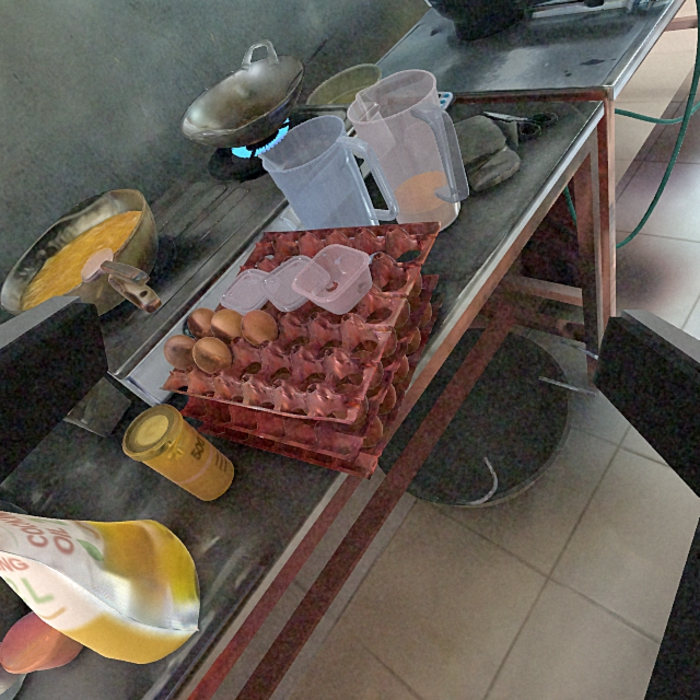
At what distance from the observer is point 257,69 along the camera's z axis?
106.1 cm

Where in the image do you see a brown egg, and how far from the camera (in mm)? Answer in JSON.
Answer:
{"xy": [213, 348], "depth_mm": 591}

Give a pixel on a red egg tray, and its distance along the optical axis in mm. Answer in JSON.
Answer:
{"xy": [317, 406], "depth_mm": 513}

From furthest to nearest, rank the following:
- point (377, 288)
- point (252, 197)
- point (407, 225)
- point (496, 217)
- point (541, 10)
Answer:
point (541, 10) → point (252, 197) → point (496, 217) → point (407, 225) → point (377, 288)

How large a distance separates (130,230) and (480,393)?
1152 millimetres

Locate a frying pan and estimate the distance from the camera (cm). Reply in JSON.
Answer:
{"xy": [143, 258], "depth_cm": 79.6}

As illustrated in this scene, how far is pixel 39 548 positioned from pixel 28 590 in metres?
0.057

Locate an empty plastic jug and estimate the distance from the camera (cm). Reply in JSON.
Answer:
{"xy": [324, 150], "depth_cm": 80.1}

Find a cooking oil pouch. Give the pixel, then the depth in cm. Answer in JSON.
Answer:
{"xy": [140, 594], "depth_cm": 51.8}

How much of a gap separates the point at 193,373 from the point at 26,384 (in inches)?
22.40

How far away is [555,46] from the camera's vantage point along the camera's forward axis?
1.077 m

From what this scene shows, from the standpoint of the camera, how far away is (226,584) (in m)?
0.585

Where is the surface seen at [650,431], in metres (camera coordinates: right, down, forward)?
(0.041, 0.011, 0.069)

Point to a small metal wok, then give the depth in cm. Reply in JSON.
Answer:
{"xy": [209, 112], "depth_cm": 106.4}

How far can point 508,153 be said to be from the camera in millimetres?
835

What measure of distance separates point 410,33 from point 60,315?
1662 millimetres

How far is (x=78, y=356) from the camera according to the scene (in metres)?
0.075

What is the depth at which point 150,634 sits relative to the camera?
528 mm

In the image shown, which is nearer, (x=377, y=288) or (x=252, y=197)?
(x=377, y=288)

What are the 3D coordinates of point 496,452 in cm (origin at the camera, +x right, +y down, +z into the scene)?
(42.9, 30.1, 146.9)

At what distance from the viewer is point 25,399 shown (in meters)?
0.062

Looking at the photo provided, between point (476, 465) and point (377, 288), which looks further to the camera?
point (476, 465)

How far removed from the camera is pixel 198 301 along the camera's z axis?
0.802m
